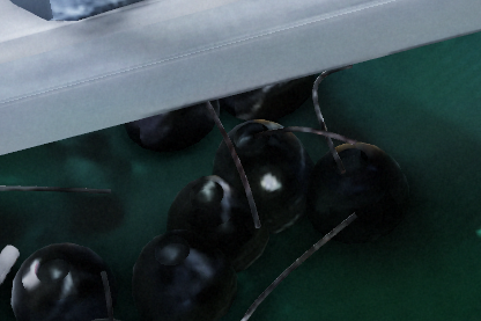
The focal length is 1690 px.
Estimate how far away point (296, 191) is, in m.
1.272
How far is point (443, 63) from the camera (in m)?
1.347
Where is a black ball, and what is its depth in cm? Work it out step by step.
Location: (200, 203)
Edge pixels: (177, 194), (265, 247)
Span in pixels = √((265 − 177)² + (247 − 194)²) = 103 px
Real span ≈ 7.9 cm
Depth = focal length × real span / span in pixels = 1690 × 7.9 / 103 = 129.6 cm
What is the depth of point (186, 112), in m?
1.332
